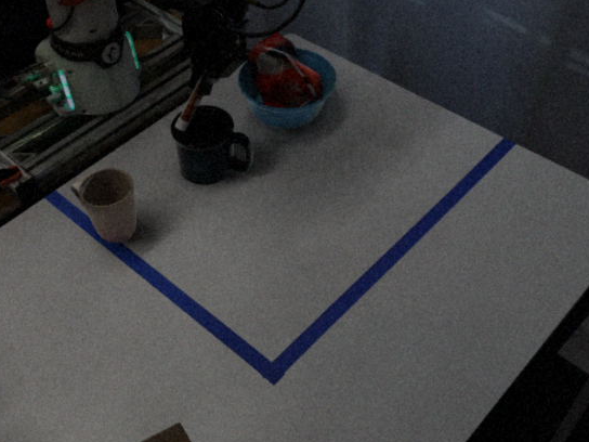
### I want to know how far the spot at (16,263) is from the dark cup at (216,144). (in centimetres)
36.4 cm.

### What depth would a depth sensor at the camera report for the spot at (478,252)? (in centimetres)
117.3 cm.

### What is the depth value of the dark cup at (216,144)? (in centimetres)
119.9 cm.

### From this vantage point, how far off is the beige cup at (118,221)? (in centimetres)
112.7 cm.

### How far is the spot at (546,298) from where the picture was taken? (in centimetres)
111.7 cm.

### distance camera the spot at (483,215)
(in centimetres)
122.5 cm.

### depth from camera for the spot at (575,241)
(in centimetres)
119.1 cm.

### Along the viewing direction, how far away is the spot at (70,427)? (in centimetres)
96.9 cm.

